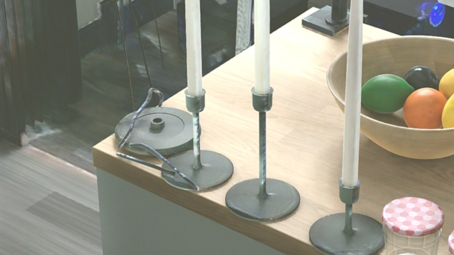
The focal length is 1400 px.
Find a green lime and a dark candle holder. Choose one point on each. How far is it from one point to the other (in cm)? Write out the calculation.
Green lime: pixel (389, 97), depth ~ 231.8 cm
Dark candle holder: pixel (275, 200), depth ~ 219.2 cm
Offset in the image plane ~ 25.2 cm
Depth offset = 231.8 - 219.2 = 12.6 cm
Distance = sqrt(offset in the image plane**2 + depth offset**2) = sqrt(25.2**2 + 12.6**2) = 28.2 cm
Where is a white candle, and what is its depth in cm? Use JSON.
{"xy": [259, 81], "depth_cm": 208.2}
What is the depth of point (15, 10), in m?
3.724
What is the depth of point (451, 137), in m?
2.174
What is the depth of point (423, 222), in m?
1.985
